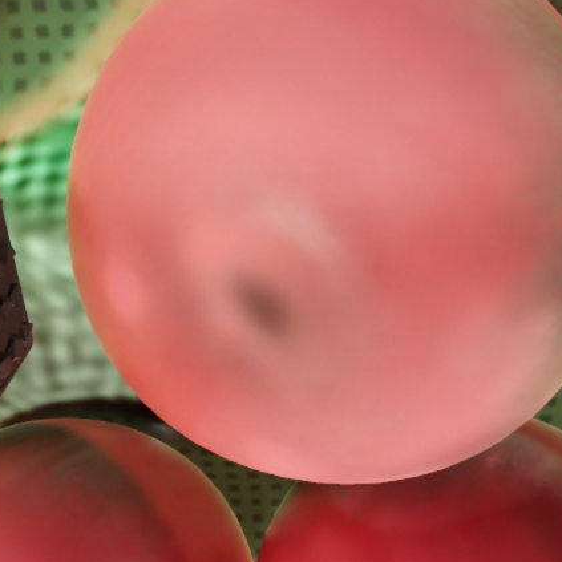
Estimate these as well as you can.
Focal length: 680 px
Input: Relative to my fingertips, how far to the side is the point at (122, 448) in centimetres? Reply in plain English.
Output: Roughly 4.0 cm left for the point at (122, 448).
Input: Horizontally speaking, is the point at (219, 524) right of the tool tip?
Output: No
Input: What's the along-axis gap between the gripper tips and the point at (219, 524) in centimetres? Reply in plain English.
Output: 1.7 cm forward.
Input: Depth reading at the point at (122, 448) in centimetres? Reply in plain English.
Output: The depth is 13.8 cm.
